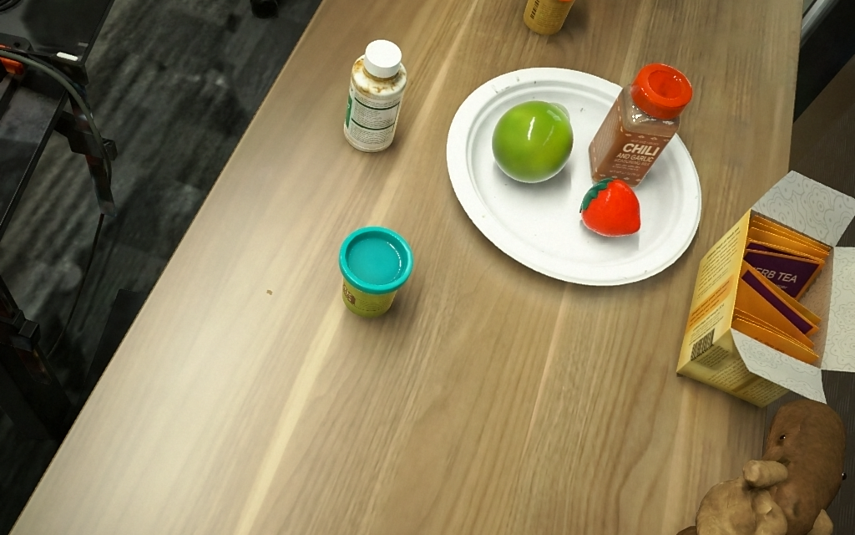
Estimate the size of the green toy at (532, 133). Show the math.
Physical size ≈ 6.5 cm
Edge pixels: (532, 100), (532, 183)
Apparent size = 183 - 100 = 83 px
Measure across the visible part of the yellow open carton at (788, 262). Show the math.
Physical size ≈ 17.0 cm
Edge pixels: (758, 406), (807, 178)
Apparent size = √((807 - 758)² + (406 - 178)²) = 233 px
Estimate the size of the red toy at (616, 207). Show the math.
Physical size ≈ 4.7 cm
Edge pixels: (580, 207), (640, 207)
Apparent size = 640 - 580 = 60 px
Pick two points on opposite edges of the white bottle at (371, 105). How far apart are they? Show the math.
Physical size ≈ 4.1 cm
Edge pixels: (348, 100), (399, 111)
Apparent size = √((399 - 348)² + (111 - 100)²) = 52 px
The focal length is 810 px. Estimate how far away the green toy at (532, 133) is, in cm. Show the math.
Distance = focal length · physical size / apparent size = 810 · 6.5 / 83 = 63.4 cm
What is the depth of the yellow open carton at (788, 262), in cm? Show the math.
Distance = focal length · physical size / apparent size = 810 · 17.0 / 233 = 59.1 cm
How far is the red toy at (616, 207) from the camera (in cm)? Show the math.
Distance = focal length · physical size / apparent size = 810 · 4.7 / 60 = 63.5 cm
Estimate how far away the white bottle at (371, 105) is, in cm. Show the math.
Distance = focal length · physical size / apparent size = 810 · 4.1 / 52 = 63.9 cm
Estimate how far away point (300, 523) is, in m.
0.51
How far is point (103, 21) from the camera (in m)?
0.91
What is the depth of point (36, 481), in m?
1.49
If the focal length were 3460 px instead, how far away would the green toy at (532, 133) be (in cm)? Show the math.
Distance = focal length · physical size / apparent size = 3460 · 6.5 / 83 = 271.0 cm
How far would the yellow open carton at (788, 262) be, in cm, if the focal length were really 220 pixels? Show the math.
Distance = focal length · physical size / apparent size = 220 · 17.0 / 233 = 16.1 cm
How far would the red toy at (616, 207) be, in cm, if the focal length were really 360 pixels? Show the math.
Distance = focal length · physical size / apparent size = 360 · 4.7 / 60 = 28.2 cm
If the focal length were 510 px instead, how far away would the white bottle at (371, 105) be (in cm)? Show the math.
Distance = focal length · physical size / apparent size = 510 · 4.1 / 52 = 40.2 cm
